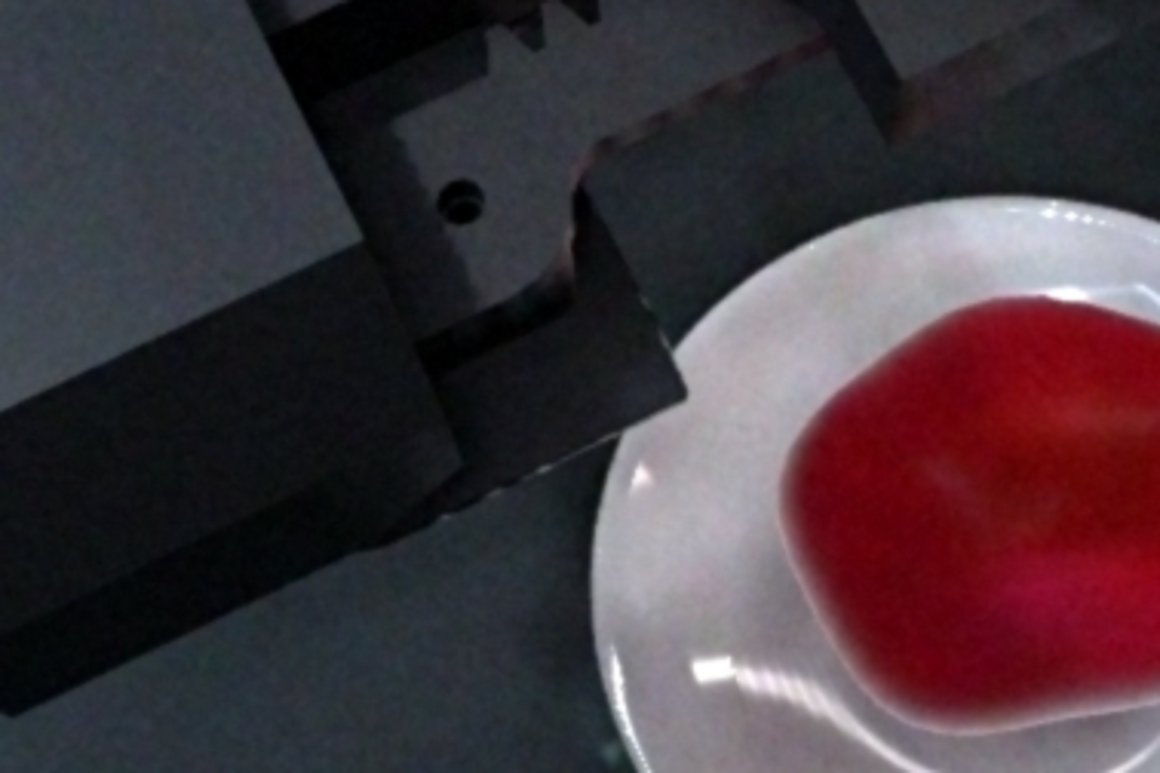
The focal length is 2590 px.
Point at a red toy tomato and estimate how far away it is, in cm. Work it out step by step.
Position in the image: (1032, 550)
Edges: (995, 298), (1069, 717)
Apparent span = sqrt((1069 - 995)**2 + (717 - 298)**2) = 425 px
Physical span ~ 4.5 cm
Depth = focal length * physical span / apparent span = 2590 * 4.5 / 425 = 27.4 cm
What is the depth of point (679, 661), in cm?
30.2
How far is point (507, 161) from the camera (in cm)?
16.2
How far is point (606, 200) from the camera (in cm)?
33.4
